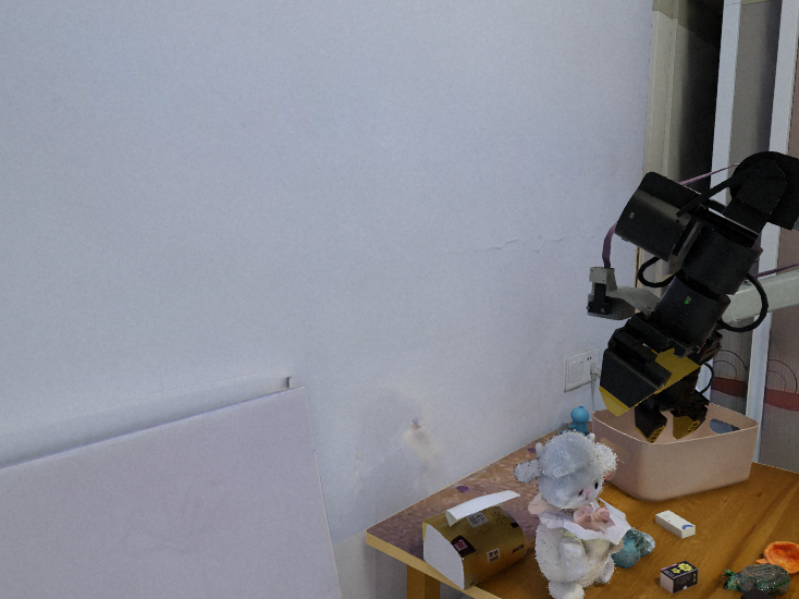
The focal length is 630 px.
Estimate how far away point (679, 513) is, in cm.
104.9
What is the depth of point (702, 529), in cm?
99.7
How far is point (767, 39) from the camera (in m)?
1.51
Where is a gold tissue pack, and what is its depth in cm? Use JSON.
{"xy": [461, 546], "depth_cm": 83.3}
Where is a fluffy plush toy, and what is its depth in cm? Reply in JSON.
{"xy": [577, 523], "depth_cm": 77.1}
